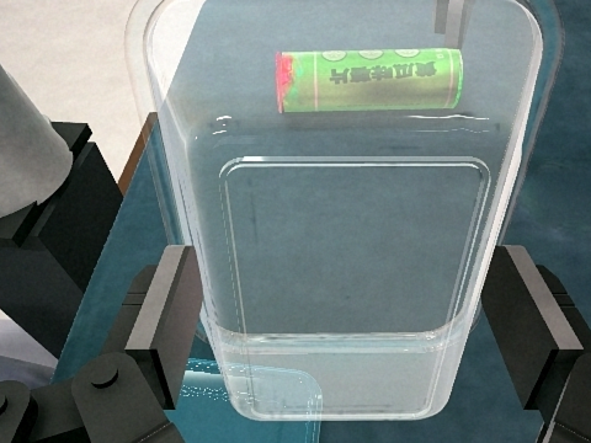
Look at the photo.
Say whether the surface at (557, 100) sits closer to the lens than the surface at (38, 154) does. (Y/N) N
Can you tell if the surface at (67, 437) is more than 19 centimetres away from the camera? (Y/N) N
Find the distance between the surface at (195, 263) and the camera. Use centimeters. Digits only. 12.8
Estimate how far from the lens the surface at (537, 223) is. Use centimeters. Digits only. 42.8
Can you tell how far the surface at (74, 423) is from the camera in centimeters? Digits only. 8.7
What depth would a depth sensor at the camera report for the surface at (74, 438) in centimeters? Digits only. 8.8
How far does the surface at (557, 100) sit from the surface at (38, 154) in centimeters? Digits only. 58.3
